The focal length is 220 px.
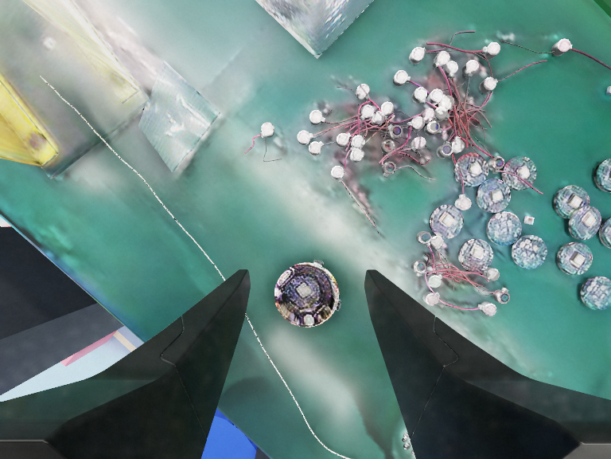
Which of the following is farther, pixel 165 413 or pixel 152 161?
pixel 152 161

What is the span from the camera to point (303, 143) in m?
0.136

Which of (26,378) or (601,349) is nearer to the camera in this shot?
(601,349)

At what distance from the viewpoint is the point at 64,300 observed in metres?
0.254

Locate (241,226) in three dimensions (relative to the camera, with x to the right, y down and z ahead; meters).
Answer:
(-0.041, -0.002, 0.141)

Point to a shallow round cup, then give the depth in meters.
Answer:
(305, 318), 0.138 meters

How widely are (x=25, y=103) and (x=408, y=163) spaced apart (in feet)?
0.780

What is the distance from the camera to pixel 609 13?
0.458 ft

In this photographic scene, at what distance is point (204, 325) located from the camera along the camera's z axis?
2.58 inches

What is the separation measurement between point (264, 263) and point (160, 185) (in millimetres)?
82

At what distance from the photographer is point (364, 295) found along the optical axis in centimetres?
14.3

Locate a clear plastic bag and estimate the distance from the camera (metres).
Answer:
(186, 123), 0.135 metres

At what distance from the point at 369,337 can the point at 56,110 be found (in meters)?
0.239

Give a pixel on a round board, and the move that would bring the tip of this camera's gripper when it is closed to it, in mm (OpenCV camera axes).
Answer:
[500,223], offset (120, -27, 34)

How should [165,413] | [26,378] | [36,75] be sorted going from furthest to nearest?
[26,378]
[36,75]
[165,413]

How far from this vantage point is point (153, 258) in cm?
14.1

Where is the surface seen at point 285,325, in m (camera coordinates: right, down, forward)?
(-0.013, 0.061, 0.143)

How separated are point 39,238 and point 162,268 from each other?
0.080 meters

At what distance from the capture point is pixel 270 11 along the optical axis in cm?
13.5

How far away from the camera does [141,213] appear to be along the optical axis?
5.54 inches
